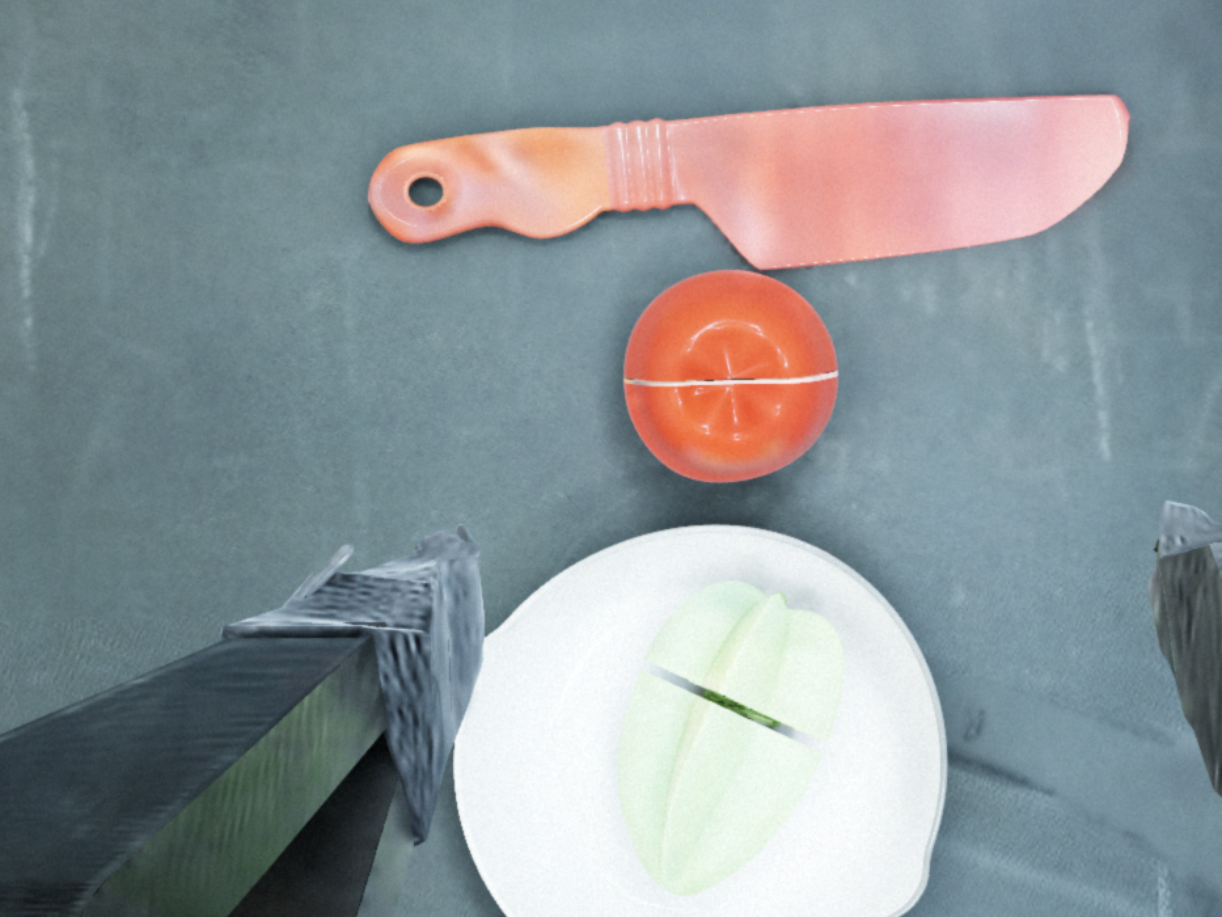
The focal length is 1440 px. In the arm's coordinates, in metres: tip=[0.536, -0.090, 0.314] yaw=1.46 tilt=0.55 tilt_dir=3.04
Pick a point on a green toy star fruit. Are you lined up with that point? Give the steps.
Green toy star fruit: at (799, 662)
Going straight down, the gripper lands at: (780, 478)
Offset right in the picture ~ 0.003 m
Offset up in the picture ~ -0.044 m
Picture right, in the arm's axes = (cos(yaw), sin(yaw)) = (cos(1.46), sin(1.46)) = (0.111, 0.994)
Picture up, in the arm's axes = (-sin(yaw), cos(yaw)) = (-0.994, 0.111)
Move = offset right * picture right + offset up * picture up = 0.003 * (0.111, 0.994) + (-0.044) * (-0.994, 0.111) = (0.044, -0.002) m
Goal = tip + move = (0.536, -0.090) + (0.044, -0.002) = (0.580, -0.092) m
Length of the move = sqrt(0.044**2 + (-0.002)**2) = 0.044 m
Lined up (within 0.02 m)? 0.044 >= 0.02, so no
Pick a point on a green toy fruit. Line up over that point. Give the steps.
Green toy fruit: at (723, 806)
Going straight down, the gripper lands at: (780, 478)
Offset right in the picture ~ -0.016 m
Offset up in the picture ~ -0.077 m
Picture right, in the arm's axes = (cos(yaw), sin(yaw)) = (cos(1.46), sin(1.46)) = (0.111, 0.994)
Picture up, in the arm's axes = (-sin(yaw), cos(yaw)) = (-0.994, 0.111)
Move = offset right * picture right + offset up * picture up = -0.016 * (0.111, 0.994) + (-0.077) * (-0.994, 0.111) = (0.075, -0.024) m
Goal = tip + move = (0.536, -0.090) + (0.075, -0.024) = (0.611, -0.114) m
Length of the move = sqrt(0.075**2 + (-0.024)**2) = 0.079 m
Already lined up (within 0.02 m)? 0.079 >= 0.02, so no
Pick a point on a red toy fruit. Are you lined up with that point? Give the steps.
Red toy fruit: at (741, 307)
Going straight down, the gripper lands at: (780, 478)
Offset right in the picture ~ -0.009 m
Offset up in the picture ~ 0.042 m
Picture right, in the arm's axes = (cos(yaw), sin(yaw)) = (cos(1.46), sin(1.46)) = (0.111, 0.994)
Picture up, in the arm's axes = (-sin(yaw), cos(yaw)) = (-0.994, 0.111)
Move = offset right * picture right + offset up * picture up = -0.009 * (0.111, 0.994) + 0.042 * (-0.994, 0.111) = (-0.043, -0.004) m
Goal = tip + move = (0.536, -0.090) + (-0.043, -0.004) = (0.493, -0.094) m
Length of the move = sqrt((-0.043)**2 + (-0.004)**2) = 0.043 m
Lined up (within 0.02 m)? 0.043 >= 0.02, so no
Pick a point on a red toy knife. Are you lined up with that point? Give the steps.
Red toy knife: at (785, 169)
Going straight down, the gripper lands at: (780, 478)
Offset right in the picture ~ 0.003 m
Offset up in the picture ~ 0.082 m
Picture right, in the arm's axes = (cos(yaw), sin(yaw)) = (cos(1.46), sin(1.46)) = (0.111, 0.994)
Picture up, in the arm's axes = (-sin(yaw), cos(yaw)) = (-0.994, 0.111)
Move = offset right * picture right + offset up * picture up = 0.003 * (0.111, 0.994) + 0.082 * (-0.994, 0.111) = (-0.081, 0.012) m
Goal = tip + move = (0.536, -0.090) + (-0.081, 0.012) = (0.455, -0.078) m
Length of the move = sqrt((-0.081)**2 + 0.012**2) = 0.082 m
Lined up (within 0.02 m)? 0.082 >= 0.02, so no
